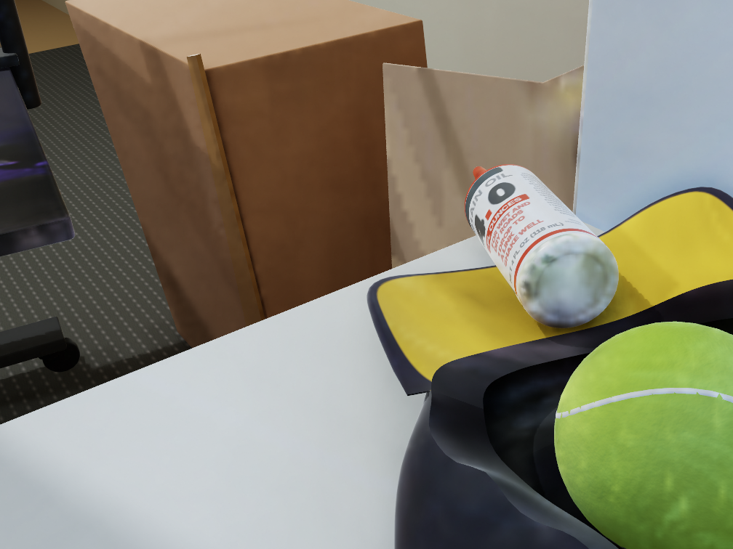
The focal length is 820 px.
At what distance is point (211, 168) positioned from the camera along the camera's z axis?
3.604 ft

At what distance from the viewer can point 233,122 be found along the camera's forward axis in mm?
1020

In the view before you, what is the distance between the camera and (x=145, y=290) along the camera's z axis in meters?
1.930

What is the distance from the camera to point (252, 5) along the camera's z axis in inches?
49.65

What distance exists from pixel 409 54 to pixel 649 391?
0.988 meters

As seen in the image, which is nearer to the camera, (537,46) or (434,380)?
(434,380)

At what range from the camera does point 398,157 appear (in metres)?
1.003

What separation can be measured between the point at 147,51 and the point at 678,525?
1.054m

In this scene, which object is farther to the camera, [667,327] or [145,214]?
[145,214]

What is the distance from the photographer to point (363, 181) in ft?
3.848

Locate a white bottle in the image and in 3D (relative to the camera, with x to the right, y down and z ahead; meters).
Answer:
(519, 213), at (0.065, -0.026, 0.349)

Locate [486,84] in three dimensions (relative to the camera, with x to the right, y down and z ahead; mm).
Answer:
(120, -190, 819)

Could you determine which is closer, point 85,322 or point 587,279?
point 587,279

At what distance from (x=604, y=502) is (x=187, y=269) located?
4.259 ft

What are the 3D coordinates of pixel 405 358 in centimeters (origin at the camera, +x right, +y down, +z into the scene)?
(1.3, 2.9, 28.0)

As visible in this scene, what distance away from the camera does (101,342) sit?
1.754 metres

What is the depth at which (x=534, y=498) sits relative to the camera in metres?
0.206

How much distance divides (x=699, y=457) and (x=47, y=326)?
1611 mm
